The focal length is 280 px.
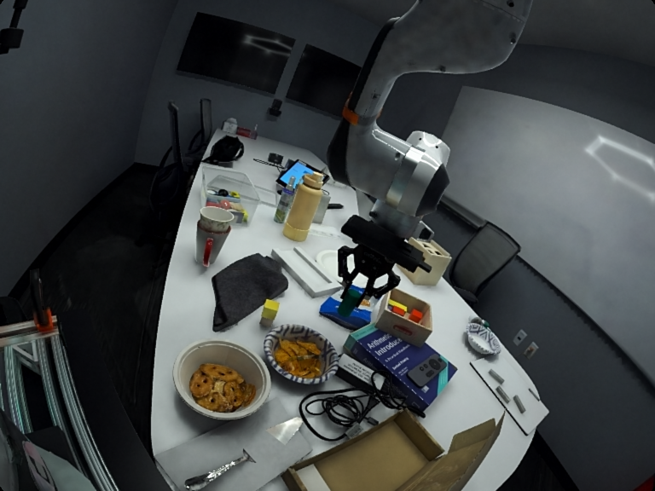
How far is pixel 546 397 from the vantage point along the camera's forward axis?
130.4cm

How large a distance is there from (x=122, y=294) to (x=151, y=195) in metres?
0.623

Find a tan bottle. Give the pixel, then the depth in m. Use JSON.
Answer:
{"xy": [303, 223], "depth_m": 0.990}

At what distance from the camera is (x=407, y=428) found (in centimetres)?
44.0

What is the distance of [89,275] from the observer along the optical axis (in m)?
1.304

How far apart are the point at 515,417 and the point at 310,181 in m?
0.970

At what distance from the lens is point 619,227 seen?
3.409ft

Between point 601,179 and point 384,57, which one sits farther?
point 601,179

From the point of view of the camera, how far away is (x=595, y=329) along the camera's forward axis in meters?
1.124

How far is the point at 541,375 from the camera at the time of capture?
1.389 metres

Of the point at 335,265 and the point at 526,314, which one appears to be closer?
the point at 335,265

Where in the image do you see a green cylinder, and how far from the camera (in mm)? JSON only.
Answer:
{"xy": [343, 310], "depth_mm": 570}

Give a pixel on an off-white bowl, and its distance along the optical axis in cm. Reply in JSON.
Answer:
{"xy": [231, 349], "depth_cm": 44.2}

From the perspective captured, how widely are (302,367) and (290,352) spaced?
39mm

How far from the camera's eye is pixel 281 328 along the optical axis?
54.8 centimetres

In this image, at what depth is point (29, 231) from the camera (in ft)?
3.102

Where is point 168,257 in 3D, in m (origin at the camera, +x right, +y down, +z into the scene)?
(-1.050, 0.076, 1.647)

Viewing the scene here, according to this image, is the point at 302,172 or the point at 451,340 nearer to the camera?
the point at 451,340

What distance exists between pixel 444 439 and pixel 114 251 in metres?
2.128

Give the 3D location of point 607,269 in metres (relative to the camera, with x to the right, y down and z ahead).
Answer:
(1.708, 0.148, 1.094)
